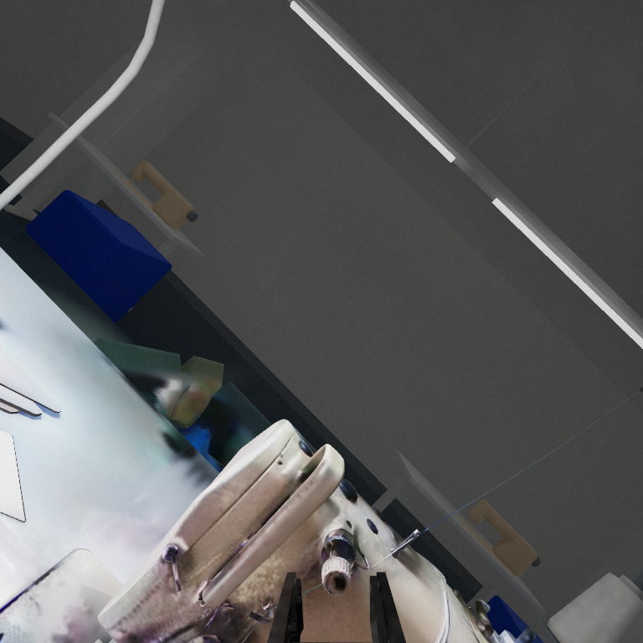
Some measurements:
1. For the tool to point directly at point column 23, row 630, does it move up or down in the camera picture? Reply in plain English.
Down, in the image.
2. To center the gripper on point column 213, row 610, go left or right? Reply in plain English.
My answer: left.
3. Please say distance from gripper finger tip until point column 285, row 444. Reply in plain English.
The fingertips are 81 mm from point column 285, row 444.
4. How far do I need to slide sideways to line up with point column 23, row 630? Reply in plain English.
208 mm to the left.
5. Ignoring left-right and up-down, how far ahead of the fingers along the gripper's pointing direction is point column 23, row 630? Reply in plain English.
90 mm.
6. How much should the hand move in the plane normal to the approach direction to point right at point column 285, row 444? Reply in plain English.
Shift 30 mm to the left and 47 mm up.
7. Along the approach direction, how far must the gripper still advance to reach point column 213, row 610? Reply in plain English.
36 mm.
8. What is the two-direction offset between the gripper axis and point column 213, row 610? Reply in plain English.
Aligning the claw with point column 213, row 610 in the gripper frame takes 64 mm to the left and 32 mm down.
